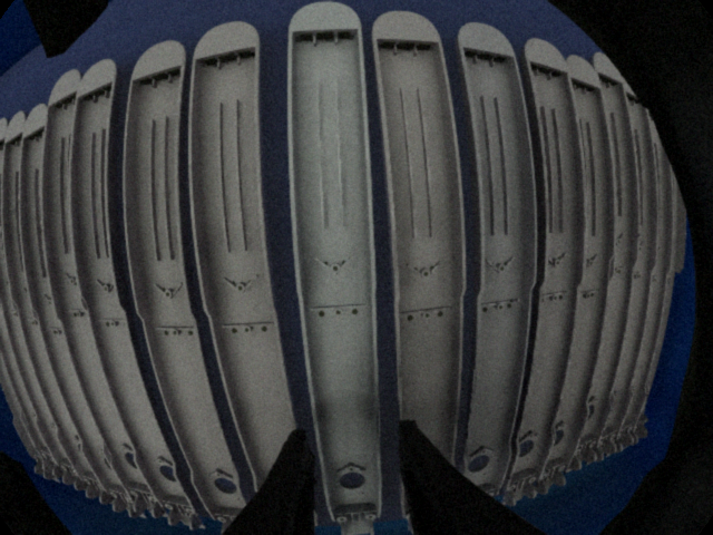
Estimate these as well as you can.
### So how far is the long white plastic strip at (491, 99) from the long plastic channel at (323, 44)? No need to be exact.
Straight line: 7 cm.

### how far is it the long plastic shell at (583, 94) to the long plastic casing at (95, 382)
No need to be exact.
Roughly 31 cm in a straight line.

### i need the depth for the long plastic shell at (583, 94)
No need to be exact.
Somewhere near 11 cm.

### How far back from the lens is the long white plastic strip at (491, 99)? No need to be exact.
11 cm from the camera.

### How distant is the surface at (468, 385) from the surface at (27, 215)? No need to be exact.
Around 25 cm.

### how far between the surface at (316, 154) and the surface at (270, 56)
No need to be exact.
Around 5 cm, point to point.

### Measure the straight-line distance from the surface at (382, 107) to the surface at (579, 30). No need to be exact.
That's roughly 15 cm.

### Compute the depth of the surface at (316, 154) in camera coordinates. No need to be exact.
The depth is 11 cm.

